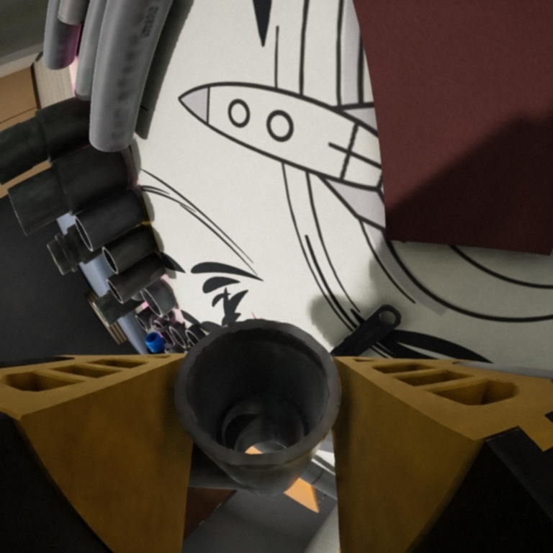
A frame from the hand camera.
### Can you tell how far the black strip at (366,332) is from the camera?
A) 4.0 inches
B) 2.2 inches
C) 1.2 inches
A

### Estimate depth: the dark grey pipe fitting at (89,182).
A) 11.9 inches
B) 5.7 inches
B

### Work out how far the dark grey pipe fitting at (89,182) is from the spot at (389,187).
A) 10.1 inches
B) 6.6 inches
B

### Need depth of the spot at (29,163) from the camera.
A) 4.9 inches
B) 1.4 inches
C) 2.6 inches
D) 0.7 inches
A

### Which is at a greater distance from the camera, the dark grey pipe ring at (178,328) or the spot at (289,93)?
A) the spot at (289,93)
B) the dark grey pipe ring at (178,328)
B

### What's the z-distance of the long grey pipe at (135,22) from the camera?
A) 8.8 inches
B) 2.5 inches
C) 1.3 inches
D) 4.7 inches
B

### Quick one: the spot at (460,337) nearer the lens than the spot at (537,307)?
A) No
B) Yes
A

